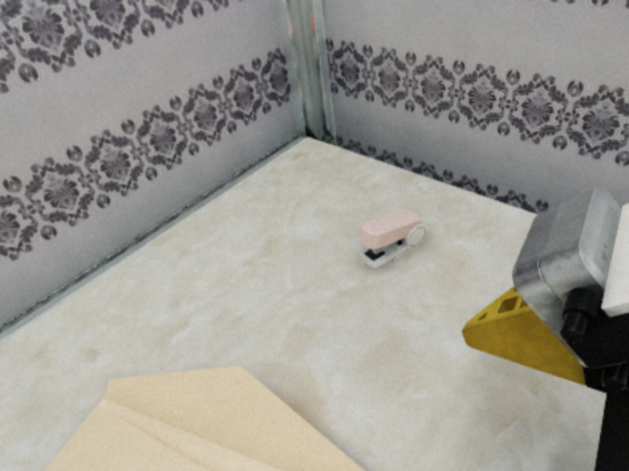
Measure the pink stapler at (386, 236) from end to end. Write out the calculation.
Actual span ≈ 6.4 cm
Endpoints: (359, 254), (418, 216)
Span in pixels = sqrt((418 - 359)^2 + (254 - 216)^2) = 70 px
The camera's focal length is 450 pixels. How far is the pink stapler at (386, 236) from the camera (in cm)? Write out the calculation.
Distance from the camera = focal length * actual span / span in pixels = 450 * 6.4 / 70 = 41.1 cm
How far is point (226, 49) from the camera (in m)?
0.511
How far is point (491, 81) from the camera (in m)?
0.466
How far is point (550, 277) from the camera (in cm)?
12.6
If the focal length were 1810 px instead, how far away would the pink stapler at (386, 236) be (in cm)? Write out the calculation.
Distance from the camera = focal length * actual span / span in pixels = 1810 * 6.4 / 70 = 165.5 cm
